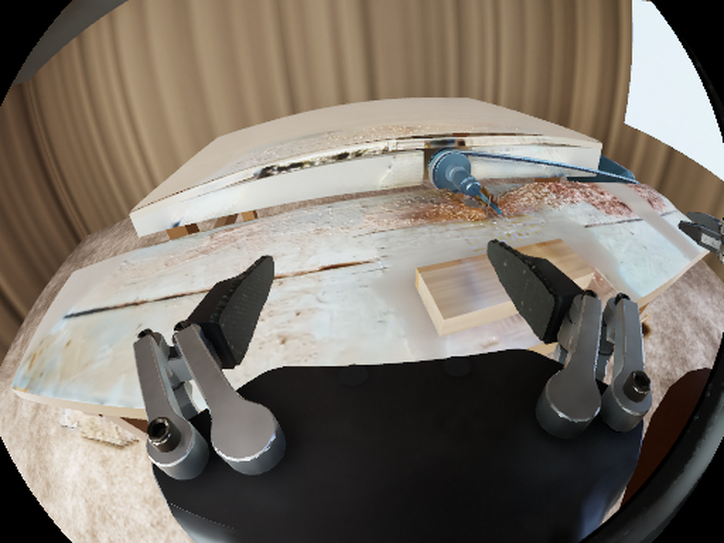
Q: Compute the lateral displacement of the spot at pixel (x=491, y=287) from the center of the fingertips. Use a full sentence.
A: The side-to-side move that centers the gripper on the spot at pixel (x=491, y=287) is 133 millimeters right.
Q: What's the forward offset of the spot at pixel (x=447, y=270) from the fingertips along the tool axis? Use a full sentence.
A: Depth-wise, along the approach, the spot at pixel (x=447, y=270) lies in front of the fingers by 140 millimeters.
Q: find the forward offset of the spot at pixel (x=574, y=269) from the fingertips along the gripper's pointing direction
Use a full sentence.
A: Along where the gripper points, the separation between its tips and the spot at pixel (x=574, y=269) is 121 millimeters.
